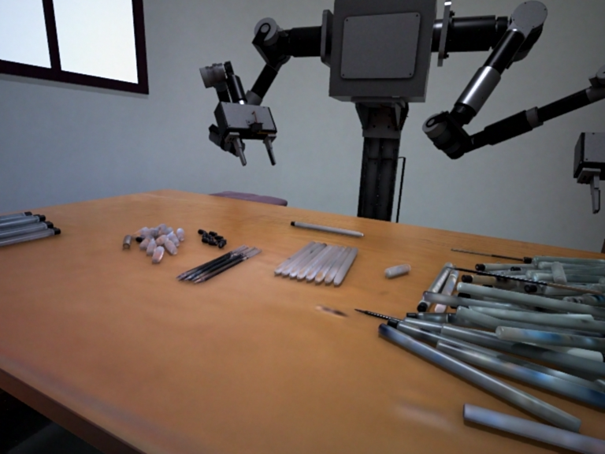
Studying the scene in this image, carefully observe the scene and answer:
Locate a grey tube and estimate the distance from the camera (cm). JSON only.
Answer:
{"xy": [546, 370], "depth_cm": 24.2}

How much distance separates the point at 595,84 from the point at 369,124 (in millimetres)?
705

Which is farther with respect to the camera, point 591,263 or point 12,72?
point 12,72

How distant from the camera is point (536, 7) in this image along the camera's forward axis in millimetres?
922

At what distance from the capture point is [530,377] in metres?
0.237

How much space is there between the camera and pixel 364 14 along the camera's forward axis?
1.039m

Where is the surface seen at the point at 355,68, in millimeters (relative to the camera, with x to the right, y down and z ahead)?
(166, -496, 1078)

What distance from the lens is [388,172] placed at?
1400 millimetres

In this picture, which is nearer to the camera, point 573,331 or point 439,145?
point 573,331

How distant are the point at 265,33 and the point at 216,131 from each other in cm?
37.4

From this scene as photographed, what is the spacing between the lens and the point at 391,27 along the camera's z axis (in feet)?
3.340

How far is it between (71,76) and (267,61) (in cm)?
96.8

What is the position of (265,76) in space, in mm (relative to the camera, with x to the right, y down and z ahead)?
(-136, -556, 1278)

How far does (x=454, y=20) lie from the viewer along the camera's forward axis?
3.311 feet

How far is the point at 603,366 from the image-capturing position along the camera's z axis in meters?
0.234

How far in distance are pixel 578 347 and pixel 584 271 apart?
7.39 inches

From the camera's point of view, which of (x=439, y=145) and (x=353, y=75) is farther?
(x=353, y=75)

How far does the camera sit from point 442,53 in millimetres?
1004
